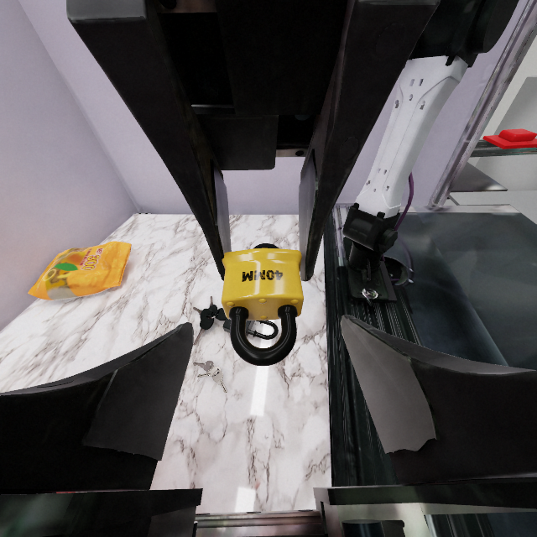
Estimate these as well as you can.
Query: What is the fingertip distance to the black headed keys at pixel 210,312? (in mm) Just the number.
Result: 315
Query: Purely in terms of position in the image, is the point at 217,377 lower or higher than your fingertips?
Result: Lower.
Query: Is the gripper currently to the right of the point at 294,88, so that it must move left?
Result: No.
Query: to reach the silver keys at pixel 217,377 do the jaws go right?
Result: No.
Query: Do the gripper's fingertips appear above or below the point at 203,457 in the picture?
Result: Above.
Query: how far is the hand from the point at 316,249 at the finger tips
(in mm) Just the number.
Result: 53
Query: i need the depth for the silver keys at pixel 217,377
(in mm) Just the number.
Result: 350
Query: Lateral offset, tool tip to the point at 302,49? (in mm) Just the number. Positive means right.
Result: 14
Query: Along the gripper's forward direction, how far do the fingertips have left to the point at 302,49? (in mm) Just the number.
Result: 27
